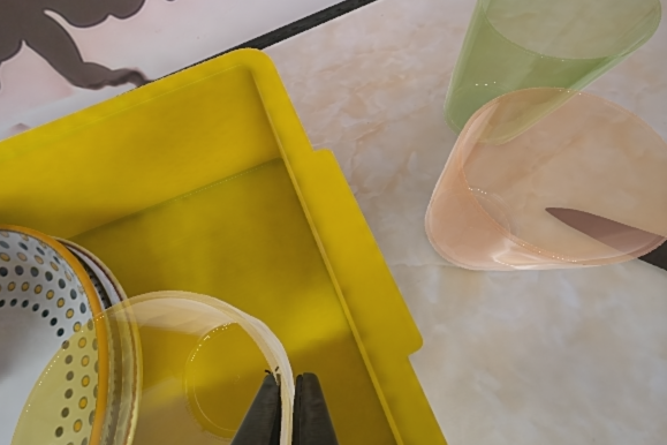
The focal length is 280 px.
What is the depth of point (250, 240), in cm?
21.5
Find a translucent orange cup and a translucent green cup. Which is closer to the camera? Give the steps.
Translucent orange cup: at (604, 165), depth ≈ 14.0 cm
Translucent green cup: at (560, 32), depth ≈ 18.8 cm
Comparison: 14.0 < 18.8
Closer: translucent orange cup
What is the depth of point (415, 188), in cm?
21.9
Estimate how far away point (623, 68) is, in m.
0.232
